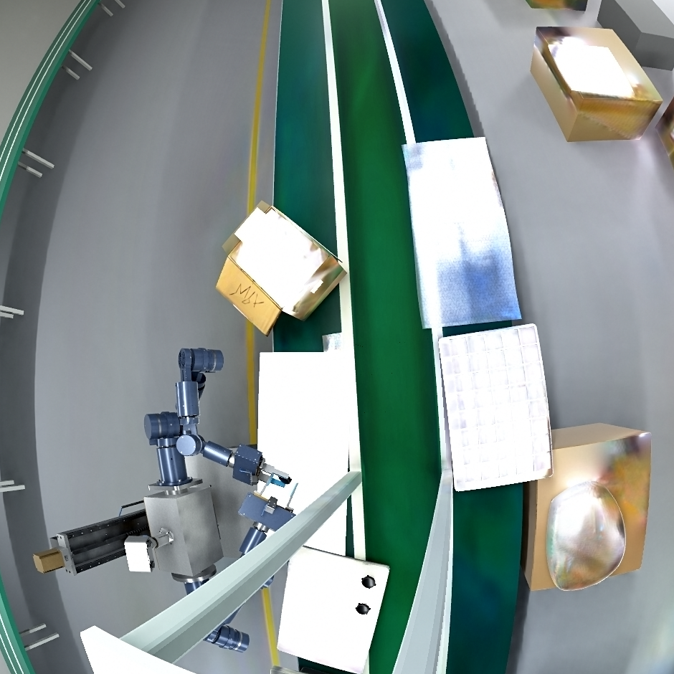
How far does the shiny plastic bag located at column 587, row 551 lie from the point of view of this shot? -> From the lens, the shiny plastic bag located at column 587, row 551 is about 37.8 in away.
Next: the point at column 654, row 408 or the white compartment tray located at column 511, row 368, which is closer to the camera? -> Between the point at column 654, row 408 and the white compartment tray located at column 511, row 368, the lens is nearest to the white compartment tray located at column 511, row 368.
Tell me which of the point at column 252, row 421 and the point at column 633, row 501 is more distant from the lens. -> Between the point at column 252, row 421 and the point at column 633, row 501, the greater distance from the camera belongs to the point at column 252, row 421.
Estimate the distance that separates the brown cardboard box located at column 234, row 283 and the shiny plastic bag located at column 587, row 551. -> The actual distance between the brown cardboard box located at column 234, row 283 and the shiny plastic bag located at column 587, row 551 is close to 61.2 in.
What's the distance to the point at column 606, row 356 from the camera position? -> The estimated depth of the point at column 606, row 356 from the camera is 59.8 in.
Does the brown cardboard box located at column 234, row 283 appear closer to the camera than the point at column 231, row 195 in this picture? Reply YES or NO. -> YES
